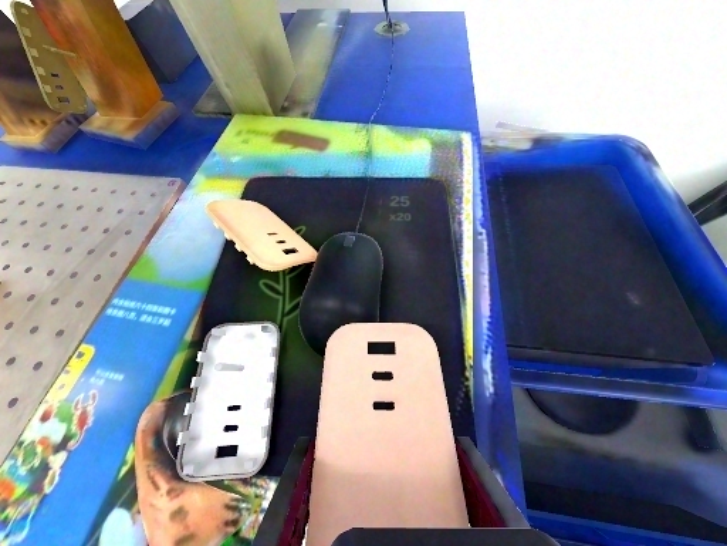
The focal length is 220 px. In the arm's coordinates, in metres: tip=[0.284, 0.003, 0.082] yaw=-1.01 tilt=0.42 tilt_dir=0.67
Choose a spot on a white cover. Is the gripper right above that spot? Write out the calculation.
White cover: at (236, 373)
Where the gripper would land: (380, 429)
Offset right in the picture ~ -0.098 m
Offset up in the picture ~ 0.032 m
Picture right, in the arm's axes = (cos(yaw), sin(yaw)) = (cos(-1.01), sin(-1.01)) = (0.532, -0.847)
Picture up, in the arm's axes = (-sin(yaw), cos(yaw)) = (0.847, 0.532)
Move = offset right * picture right + offset up * picture up = -0.098 * (0.532, -0.847) + 0.032 * (0.847, 0.532) = (-0.025, 0.100) m
Goal = tip + move = (0.284, 0.003) + (-0.025, 0.100) = (0.259, 0.103) m
Distance to move = sqrt((-0.025)**2 + 0.100**2) = 0.103 m
Lined up (within 0.02 m)? 0.103 >= 0.02, so no
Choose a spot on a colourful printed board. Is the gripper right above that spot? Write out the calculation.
Colourful printed board: at (119, 378)
Where the gripper would land: (380, 429)
Offset right in the picture ~ -0.183 m
Offset up in the picture ~ 0.028 m
Picture right, in the arm's axes = (cos(yaw), sin(yaw)) = (cos(-1.01), sin(-1.01)) = (0.532, -0.847)
Picture up, in the arm's axes = (-sin(yaw), cos(yaw)) = (0.847, 0.532)
Move = offset right * picture right + offset up * picture up = -0.183 * (0.532, -0.847) + 0.028 * (0.847, 0.532) = (-0.074, 0.170) m
Goal = tip + move = (0.284, 0.003) + (-0.074, 0.170) = (0.210, 0.173) m
Distance to move = sqrt((-0.074)**2 + 0.170**2) = 0.185 m
Lined up (within 0.02 m)? 0.185 >= 0.02, so no
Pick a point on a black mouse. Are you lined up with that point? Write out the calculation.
Black mouse: at (347, 290)
Where the gripper would land: (380, 429)
Offset right in the picture ~ -0.019 m
Offset up in the picture ~ 0.079 m
Picture right, in the arm's axes = (cos(yaw), sin(yaw)) = (cos(-1.01), sin(-1.01)) = (0.532, -0.847)
Picture up, in the arm's axes = (-sin(yaw), cos(yaw)) = (0.847, 0.532)
Move = offset right * picture right + offset up * picture up = -0.019 * (0.532, -0.847) + 0.079 * (0.847, 0.532) = (0.057, 0.058) m
Goal = tip + move = (0.284, 0.003) + (0.057, 0.058) = (0.341, 0.061) m
Distance to move = sqrt(0.057**2 + 0.058**2) = 0.081 m
Lined up (within 0.02 m)? 0.081 >= 0.02, so no
